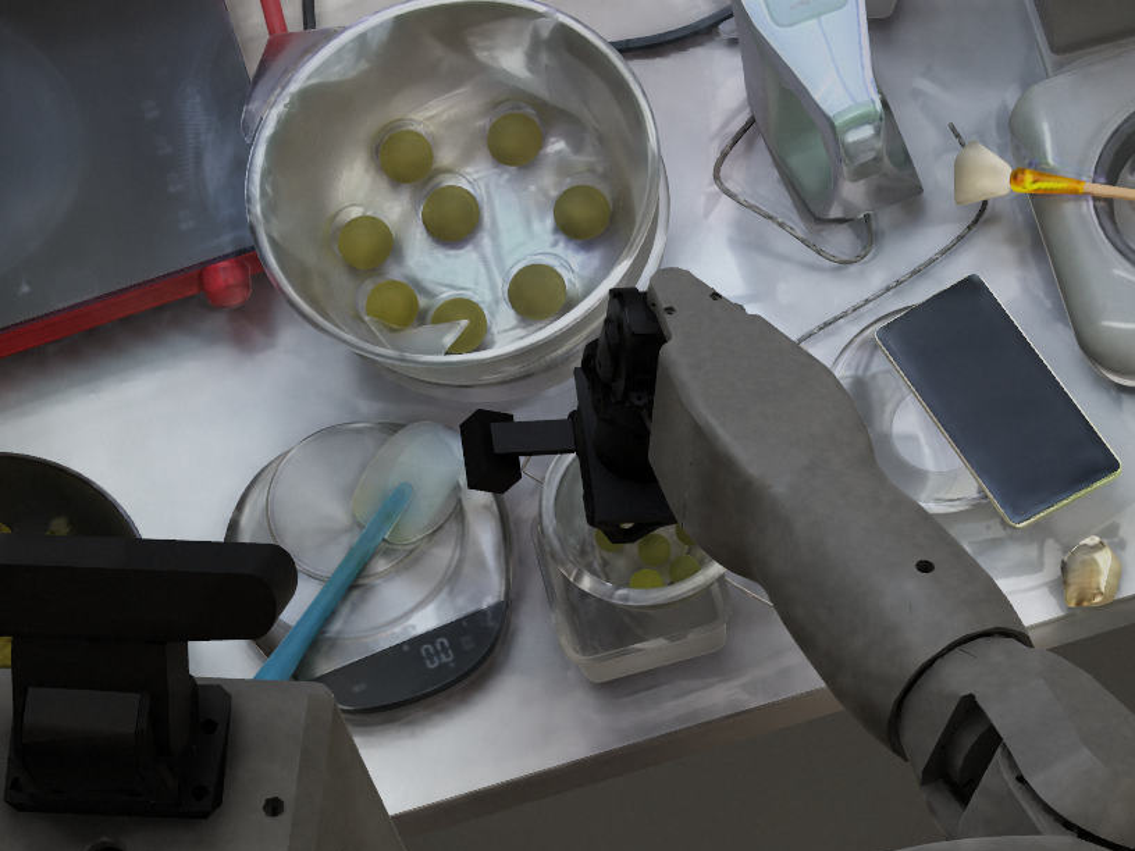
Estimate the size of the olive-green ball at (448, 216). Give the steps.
Actual span: about 3.6 cm
Edge pixels: (437, 239), (463, 187)
Span in pixels = sqrt((463 - 437)^2 + (239 - 187)^2) = 58 px
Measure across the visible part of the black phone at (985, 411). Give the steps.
Actual span: about 8.1 cm
Edge pixels: (946, 440), (1048, 366)
Span in pixels = sqrt((1048 - 946)^2 + (440 - 366)^2) = 126 px
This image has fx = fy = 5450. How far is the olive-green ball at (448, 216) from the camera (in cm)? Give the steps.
Distance from the camera = focal length * actual span / span in pixels = 5450 * 3.6 / 58 = 338.3 cm
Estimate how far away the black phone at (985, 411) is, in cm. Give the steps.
Distance from the camera = focal length * actual span / span in pixels = 5450 * 8.1 / 126 = 350.4 cm
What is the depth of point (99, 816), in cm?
243.9
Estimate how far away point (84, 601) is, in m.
2.369
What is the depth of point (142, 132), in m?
3.474
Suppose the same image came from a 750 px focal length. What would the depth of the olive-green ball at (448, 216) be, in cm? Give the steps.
Distance from the camera = focal length * actual span / span in pixels = 750 * 3.6 / 58 = 46.6 cm
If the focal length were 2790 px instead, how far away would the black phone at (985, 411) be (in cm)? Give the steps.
Distance from the camera = focal length * actual span / span in pixels = 2790 * 8.1 / 126 = 179.4 cm
